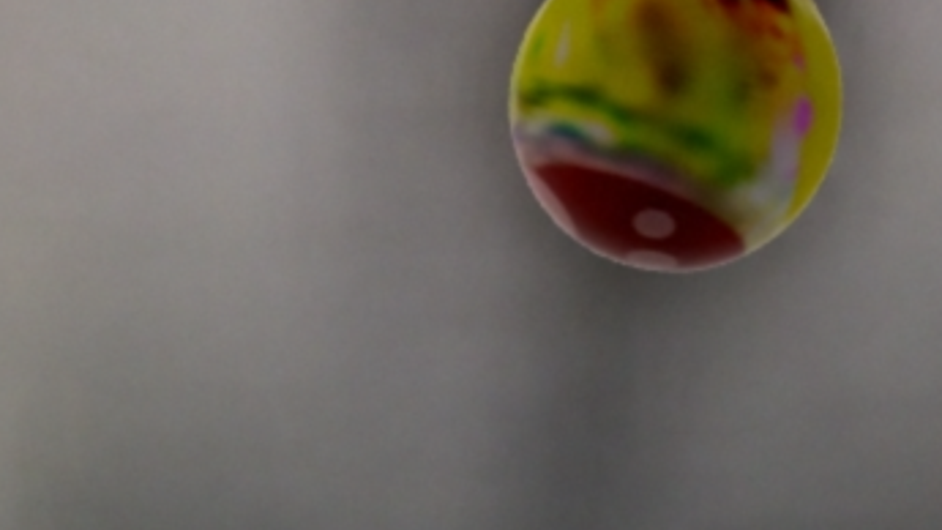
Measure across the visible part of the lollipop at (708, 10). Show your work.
Physical span ~ 2.1 cm
Edge pixels: (538, 10), (816, 10)
Span in the image = 816 - 538 = 278 px
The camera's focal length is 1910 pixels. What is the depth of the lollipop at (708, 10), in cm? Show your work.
Distance from the camera = focal length * physical span / span in the image = 1910 * 2.1 / 278 = 14.4 cm
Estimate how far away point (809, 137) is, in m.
0.142
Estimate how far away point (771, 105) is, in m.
0.139
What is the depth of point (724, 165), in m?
0.139
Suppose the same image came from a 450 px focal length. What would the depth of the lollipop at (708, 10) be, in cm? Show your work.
Distance from the camera = focal length * physical span / span in the image = 450 * 2.1 / 278 = 3.4 cm
